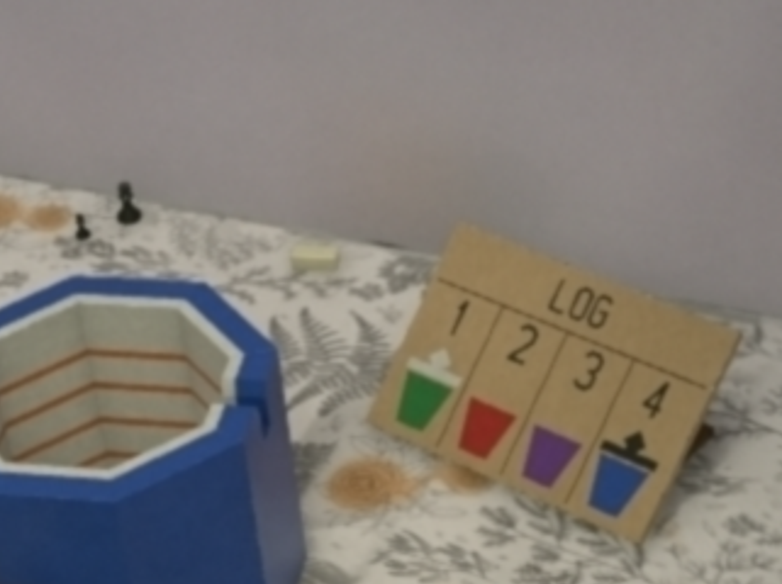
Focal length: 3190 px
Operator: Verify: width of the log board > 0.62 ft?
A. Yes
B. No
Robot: B.
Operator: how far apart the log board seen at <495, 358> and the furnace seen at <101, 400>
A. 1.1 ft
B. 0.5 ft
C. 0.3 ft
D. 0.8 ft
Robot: D.
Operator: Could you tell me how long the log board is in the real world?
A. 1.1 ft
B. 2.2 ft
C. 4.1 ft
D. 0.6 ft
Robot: D.
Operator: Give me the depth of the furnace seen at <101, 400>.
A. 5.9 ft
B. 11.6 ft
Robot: A.
